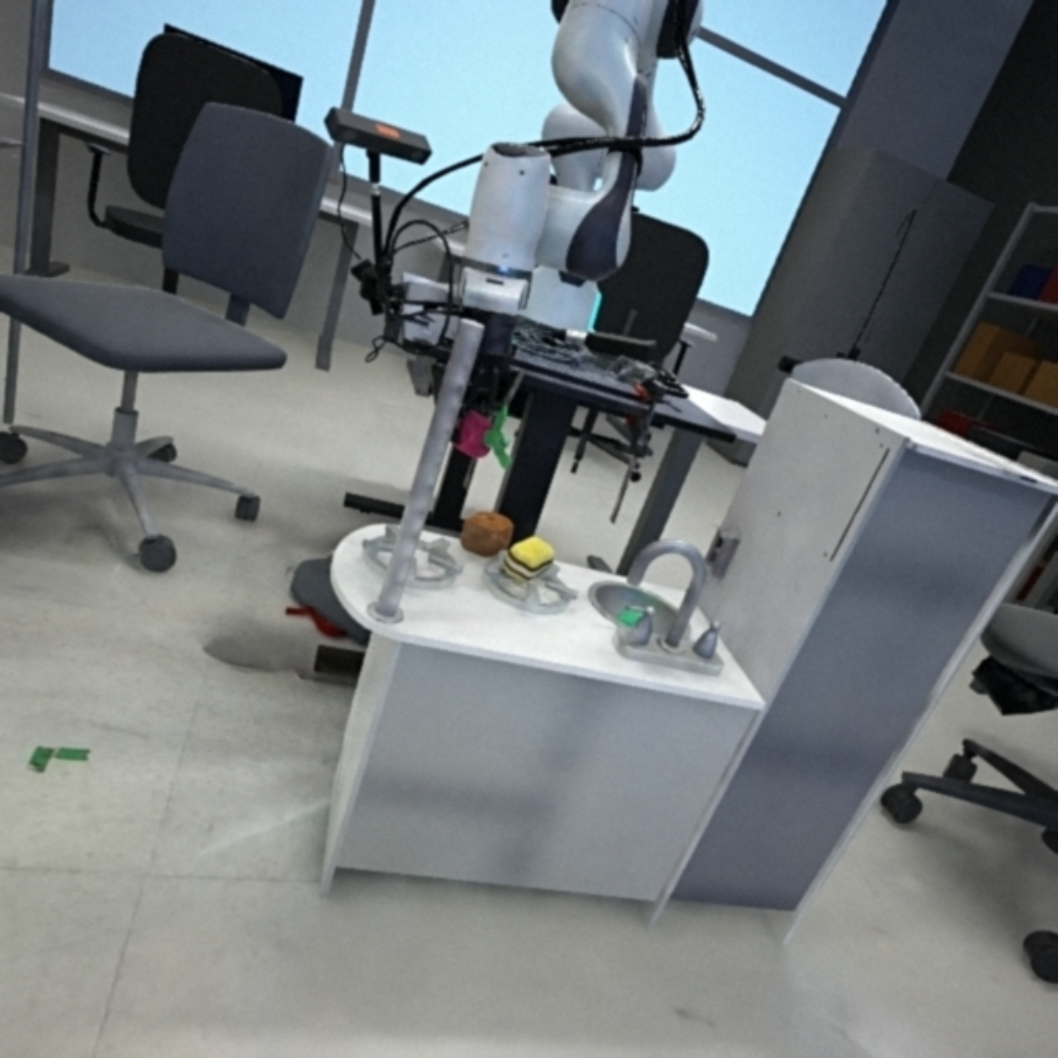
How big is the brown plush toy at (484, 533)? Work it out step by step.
True size ≈ 7.4 cm
Opposite edges: (462, 527), (510, 541)
Size in the image = sqrt((510 - 462)^2 + (541 - 527)^2) = 50 px
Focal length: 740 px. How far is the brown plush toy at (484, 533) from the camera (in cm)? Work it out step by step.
Distance from the camera = focal length * true size / size in the image = 740 * 7.4 / 50 = 109.5 cm
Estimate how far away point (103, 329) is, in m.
1.422
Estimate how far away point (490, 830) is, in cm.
101.2
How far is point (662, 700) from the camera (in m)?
0.961
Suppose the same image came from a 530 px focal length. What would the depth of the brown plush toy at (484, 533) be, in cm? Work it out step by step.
Distance from the camera = focal length * true size / size in the image = 530 * 7.4 / 50 = 78.4 cm
